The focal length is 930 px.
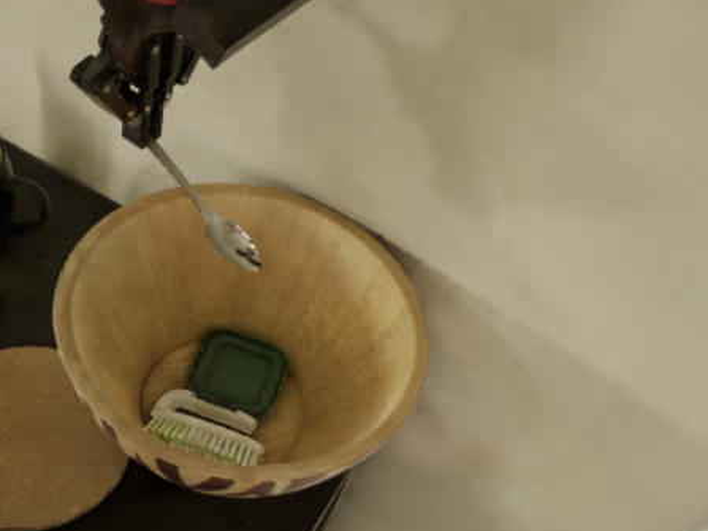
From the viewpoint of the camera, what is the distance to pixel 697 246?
0.720 metres

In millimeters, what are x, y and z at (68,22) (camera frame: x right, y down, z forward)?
(-277, -235, 894)

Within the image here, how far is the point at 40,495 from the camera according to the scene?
2.514 feet

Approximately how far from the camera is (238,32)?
0.544 metres

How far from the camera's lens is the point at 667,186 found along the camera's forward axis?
70.2 centimetres

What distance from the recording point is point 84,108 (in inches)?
37.63

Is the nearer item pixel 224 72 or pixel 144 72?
pixel 144 72

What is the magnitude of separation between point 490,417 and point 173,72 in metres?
0.480

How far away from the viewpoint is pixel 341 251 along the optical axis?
0.872 m

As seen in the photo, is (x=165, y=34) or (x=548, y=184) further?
(x=548, y=184)

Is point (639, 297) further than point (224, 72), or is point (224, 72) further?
point (224, 72)

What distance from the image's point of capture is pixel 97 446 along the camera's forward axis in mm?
809

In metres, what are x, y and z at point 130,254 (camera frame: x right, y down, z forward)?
(-0.201, -0.010, 0.828)

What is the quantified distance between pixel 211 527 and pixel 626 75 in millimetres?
496

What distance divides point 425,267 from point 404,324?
74 mm

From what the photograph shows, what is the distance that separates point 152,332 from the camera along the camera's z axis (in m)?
0.871

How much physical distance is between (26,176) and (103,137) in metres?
0.115
